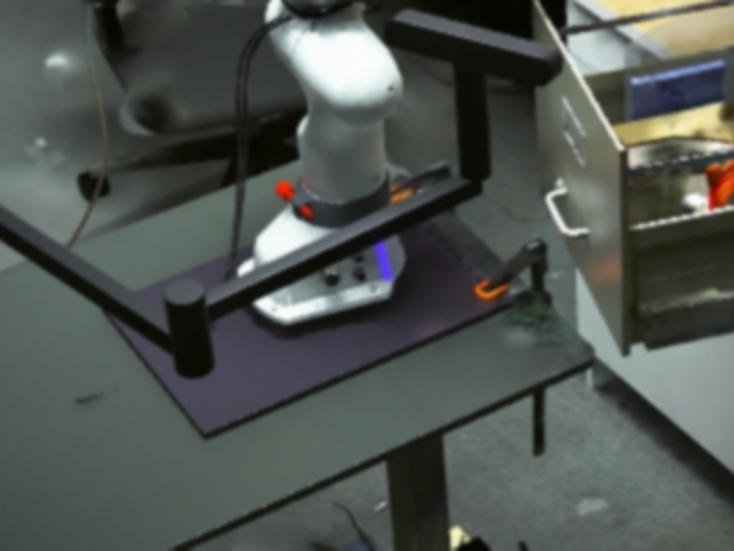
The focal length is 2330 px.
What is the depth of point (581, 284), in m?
4.107
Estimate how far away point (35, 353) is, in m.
3.055
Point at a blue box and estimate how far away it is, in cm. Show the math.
Pixel: (659, 88)
Edges: (629, 100), (724, 81)
Span in pixels = √((724 − 629)² + (100 − 81)²) = 97 px
True span ≈ 12.7 cm
Distance = focal length × true span ÷ span in pixels = 2330 × 12.7 ÷ 97 = 305.1 cm
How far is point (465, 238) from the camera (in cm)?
321.1
